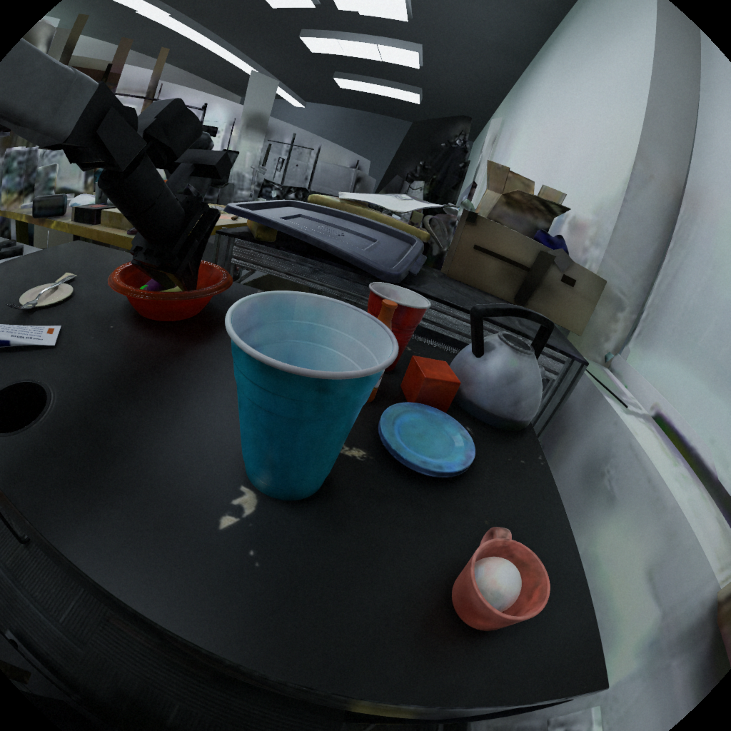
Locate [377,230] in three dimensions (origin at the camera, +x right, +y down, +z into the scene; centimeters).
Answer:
(2.8, -29.9, 68.5)

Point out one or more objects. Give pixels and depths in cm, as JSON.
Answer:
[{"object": "blue plate", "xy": [435, 445], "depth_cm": 29.9}, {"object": "grey kettle", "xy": [502, 378], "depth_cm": 35.4}, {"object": "large open carton", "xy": [567, 290], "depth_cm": 69.0}, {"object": "dark plastic lid", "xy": [375, 243], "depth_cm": 61.5}, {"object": "blue cup", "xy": [286, 448], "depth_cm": 17.4}, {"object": "red bowl", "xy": [158, 308], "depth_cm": 33.7}]

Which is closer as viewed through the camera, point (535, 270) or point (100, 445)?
point (100, 445)

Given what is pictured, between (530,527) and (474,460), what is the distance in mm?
90

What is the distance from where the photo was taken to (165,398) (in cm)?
25.5

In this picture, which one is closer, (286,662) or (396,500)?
(286,662)

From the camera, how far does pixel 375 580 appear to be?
0.175 m

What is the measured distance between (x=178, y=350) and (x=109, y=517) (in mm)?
214

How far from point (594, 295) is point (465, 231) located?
14.66 inches

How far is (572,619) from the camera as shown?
0.159 metres

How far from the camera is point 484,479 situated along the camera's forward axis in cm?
28.5

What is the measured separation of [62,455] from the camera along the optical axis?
16.2cm

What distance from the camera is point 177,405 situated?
0.835ft

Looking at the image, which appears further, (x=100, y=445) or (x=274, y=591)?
(x=100, y=445)

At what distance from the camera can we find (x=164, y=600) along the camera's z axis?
0.398 ft

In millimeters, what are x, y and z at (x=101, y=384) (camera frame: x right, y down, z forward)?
(-247, 18, 237)

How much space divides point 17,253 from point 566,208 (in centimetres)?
158.2

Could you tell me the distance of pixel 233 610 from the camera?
13.2cm
